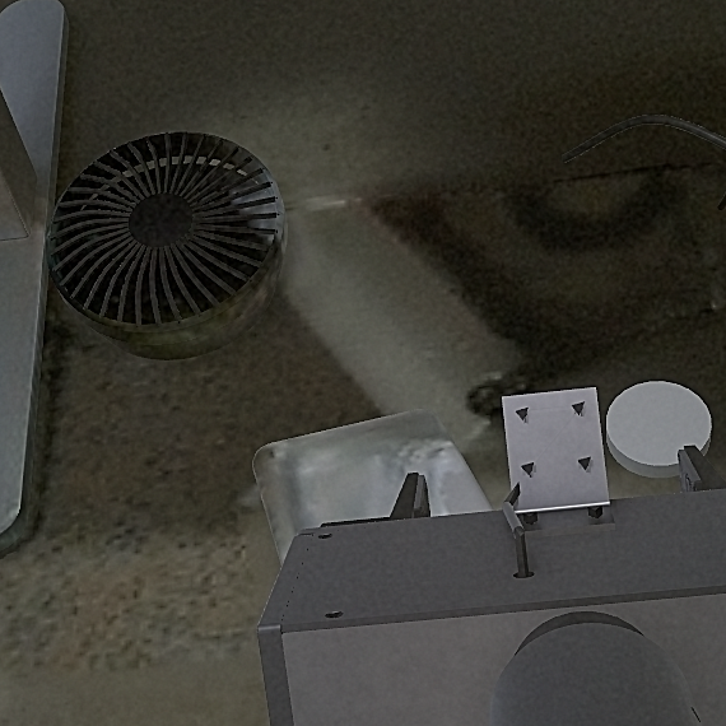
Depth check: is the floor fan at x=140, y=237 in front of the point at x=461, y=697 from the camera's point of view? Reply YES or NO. NO
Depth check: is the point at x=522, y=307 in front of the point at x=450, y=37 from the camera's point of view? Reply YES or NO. YES
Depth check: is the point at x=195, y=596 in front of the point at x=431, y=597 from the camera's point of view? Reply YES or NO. NO
